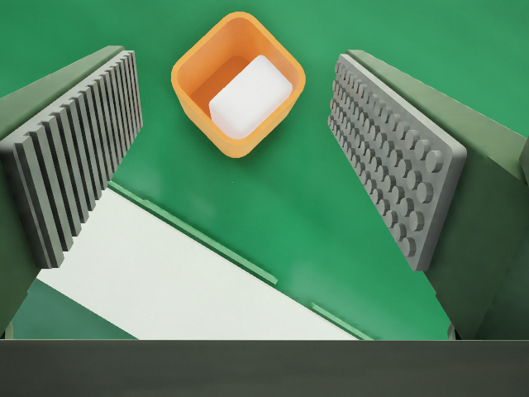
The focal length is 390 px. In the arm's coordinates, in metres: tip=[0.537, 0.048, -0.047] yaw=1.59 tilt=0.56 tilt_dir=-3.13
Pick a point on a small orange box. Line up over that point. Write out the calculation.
Small orange box: pixel (242, 76)
Spot straight below the gripper: (235, 92)
Error right in the picture ≈ 0.002 m
Error up in the picture ≈ 0.005 m
Picture right, in the arm's axes = (cos(yaw), sin(yaw)) = (cos(1.59), sin(1.59)) = (-0.019, 1.000)
Picture up, in the arm's axes = (-sin(yaw), cos(yaw)) = (-1.000, -0.019)
Move = error right × picture right + error up × picture up = 0.002 × (-0.019, 1.000) + 0.005 × (-1.000, -0.019) = (-0.005, 0.002) m
Target = tip + move = (0.537, 0.048) + (-0.005, 0.002) = (0.532, 0.050) m
Length of the move = √((-0.005)² + 0.002²) = 0.005 m
Lined up before the move (within 0.02 m)? 0.005 < 0.02, so yes
